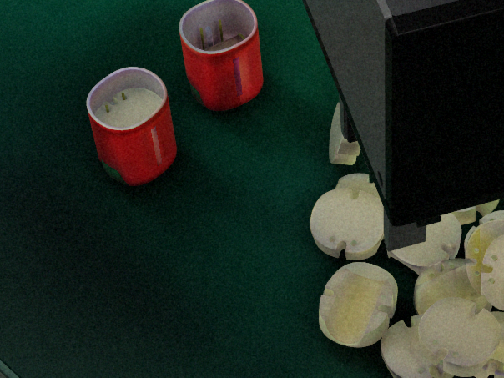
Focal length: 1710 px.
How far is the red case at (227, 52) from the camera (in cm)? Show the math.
Actual span ≈ 3.0 cm
Edges: (183, 59), (260, 47)
Span in the image = sqrt((260 - 183)^2 + (59 - 47)^2) = 78 px
Depth = focal length * actual span / span in the image = 1710 * 3.0 / 78 = 65.8 cm
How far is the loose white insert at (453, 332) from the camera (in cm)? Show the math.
Actual span ≈ 2.8 cm
Edges: (424, 313), (490, 357)
Span in the image = sqrt((490 - 424)^2 + (357 - 313)^2) = 79 px
Depth = focal length * actual span / span in the image = 1710 * 2.8 / 79 = 60.6 cm
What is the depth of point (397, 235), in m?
0.57
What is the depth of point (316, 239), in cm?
62.7
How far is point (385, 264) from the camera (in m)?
0.63
